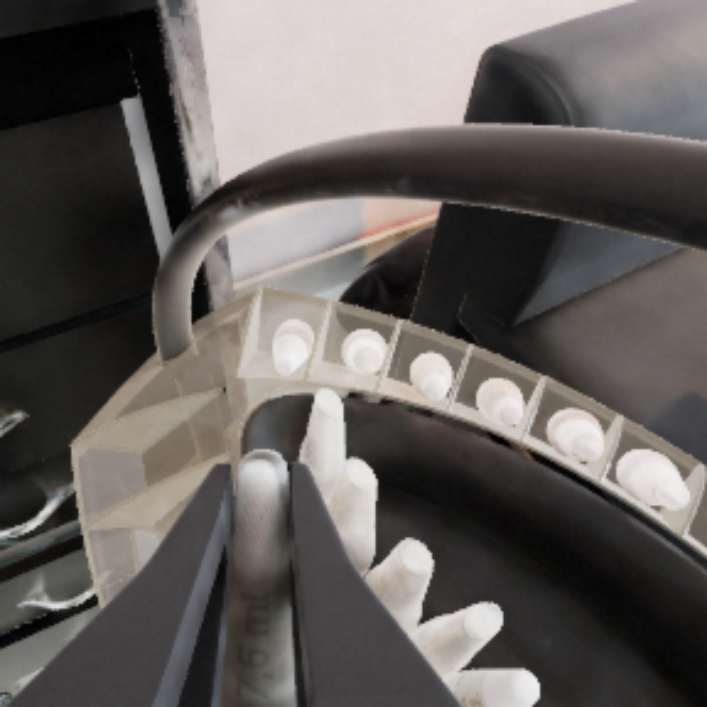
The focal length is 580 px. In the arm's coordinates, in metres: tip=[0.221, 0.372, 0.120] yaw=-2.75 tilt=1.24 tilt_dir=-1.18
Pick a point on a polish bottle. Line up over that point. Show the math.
Polish bottle: at (649, 475)
Where the gripper would land: (277, 626)
Error right in the picture ≈ 0.155 m
Error up in the picture ≈ 0.053 m
Picture right, in the arm's axes = (cos(yaw), sin(yaw)) = (cos(-2.75), sin(-2.75)) = (-0.924, -0.382)
Picture up, in the arm's axes = (-sin(yaw), cos(yaw)) = (0.382, -0.924)
Move = error right · picture right + error up · picture up = 0.155 · (-0.924, -0.382) + 0.053 · (0.382, -0.924) = (-0.123, -0.108) m
Goal = tip + move = (0.221, 0.372) + (-0.123, -0.108) = (0.098, 0.264) m
Length of the move = √((-0.123)² + (-0.108)²) = 0.164 m
Lined up before the move (within 0.02 m)? 0.164 ≥ 0.02, so no
